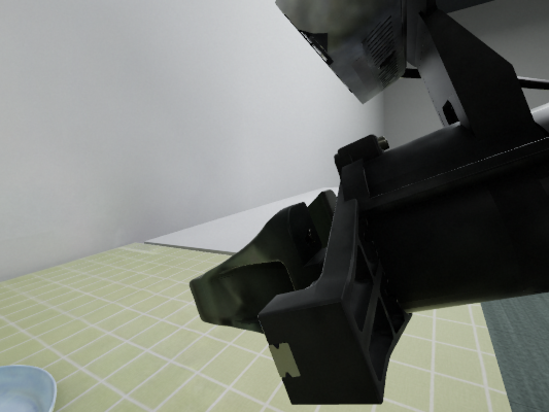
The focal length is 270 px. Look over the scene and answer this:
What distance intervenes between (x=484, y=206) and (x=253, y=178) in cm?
122.5

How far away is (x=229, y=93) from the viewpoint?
44.19 inches

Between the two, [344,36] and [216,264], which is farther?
[216,264]

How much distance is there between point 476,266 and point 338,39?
0.233 ft

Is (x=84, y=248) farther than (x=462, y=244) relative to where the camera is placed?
Yes

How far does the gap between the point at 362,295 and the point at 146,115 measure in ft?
2.94

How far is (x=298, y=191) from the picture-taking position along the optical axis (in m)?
1.68

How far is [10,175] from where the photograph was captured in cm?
56.7

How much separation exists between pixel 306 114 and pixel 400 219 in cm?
179.8

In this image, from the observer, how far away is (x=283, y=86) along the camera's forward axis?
4.943 ft

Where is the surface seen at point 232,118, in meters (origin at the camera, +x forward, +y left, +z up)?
(1.142, 0.175, 0.365)

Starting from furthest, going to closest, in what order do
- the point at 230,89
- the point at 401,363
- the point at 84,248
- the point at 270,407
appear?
the point at 230,89
the point at 84,248
the point at 401,363
the point at 270,407

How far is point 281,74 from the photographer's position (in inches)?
58.47

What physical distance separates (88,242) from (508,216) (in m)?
0.81

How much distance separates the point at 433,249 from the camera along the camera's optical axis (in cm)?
7.8

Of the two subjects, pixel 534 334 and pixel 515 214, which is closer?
pixel 515 214

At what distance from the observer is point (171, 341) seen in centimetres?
31.6

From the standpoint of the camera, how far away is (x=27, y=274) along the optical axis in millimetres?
588

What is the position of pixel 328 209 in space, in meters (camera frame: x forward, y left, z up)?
(0.139, -0.028, -0.002)

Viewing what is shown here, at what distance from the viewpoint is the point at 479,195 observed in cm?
7.3

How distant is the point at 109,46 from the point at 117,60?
3.3cm

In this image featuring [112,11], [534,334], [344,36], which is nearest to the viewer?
[344,36]

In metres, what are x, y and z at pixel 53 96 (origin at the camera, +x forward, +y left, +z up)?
(0.623, 0.494, 0.246)
